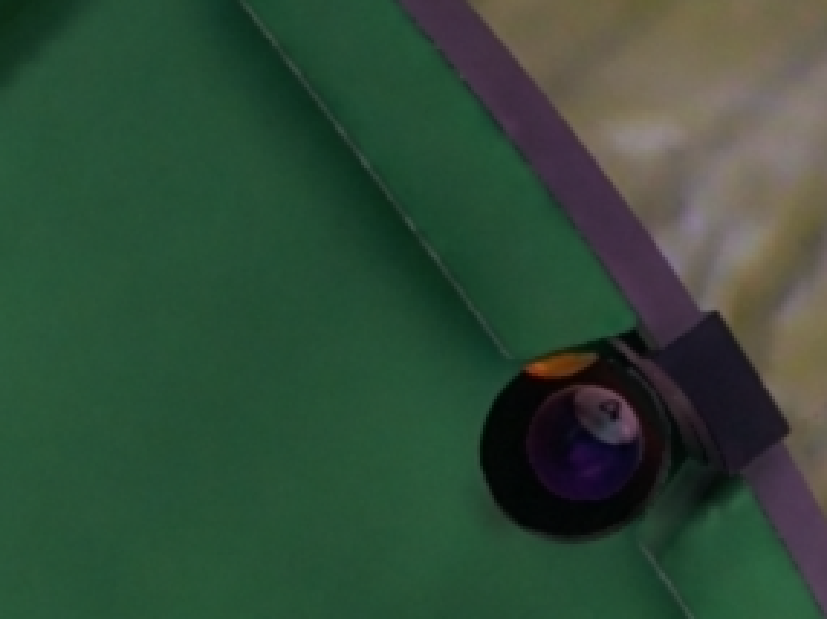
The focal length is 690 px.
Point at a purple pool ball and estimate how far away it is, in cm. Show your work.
Position in the image: (602, 455)
Edges: (526, 442), (641, 442)
Size in the image = 641 - 526 = 115 px
Physical size: about 2.4 cm
Distance from the camera = focal length * physical size / size in the image = 690 * 2.4 / 115 = 14.4 cm
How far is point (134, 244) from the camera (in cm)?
11.8
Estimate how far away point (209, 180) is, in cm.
11.7
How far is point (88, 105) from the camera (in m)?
0.115
